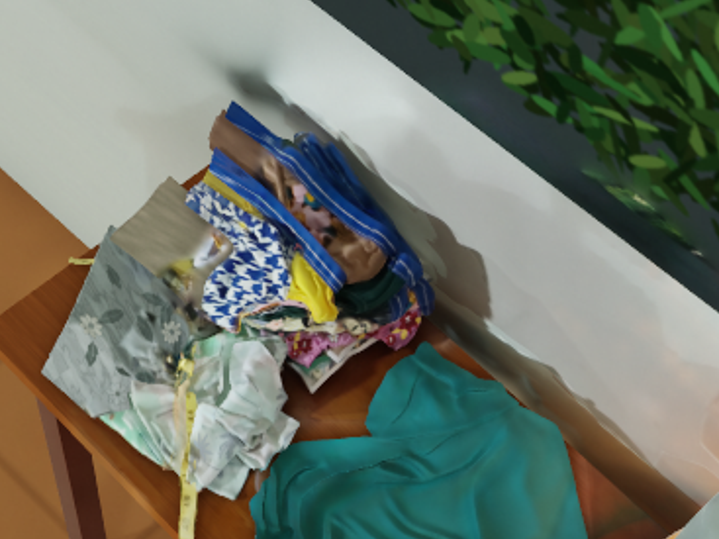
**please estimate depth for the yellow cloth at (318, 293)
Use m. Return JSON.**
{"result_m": 1.67}

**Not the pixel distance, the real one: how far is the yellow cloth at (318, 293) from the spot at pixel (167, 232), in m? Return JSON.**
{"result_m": 0.22}

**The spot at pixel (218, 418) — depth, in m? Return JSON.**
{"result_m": 1.66}

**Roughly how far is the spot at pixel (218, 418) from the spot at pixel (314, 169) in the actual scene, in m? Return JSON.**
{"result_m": 0.33}

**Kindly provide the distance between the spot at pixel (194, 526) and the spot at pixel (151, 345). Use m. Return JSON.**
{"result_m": 0.24}

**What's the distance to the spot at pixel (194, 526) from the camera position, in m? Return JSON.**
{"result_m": 1.63}

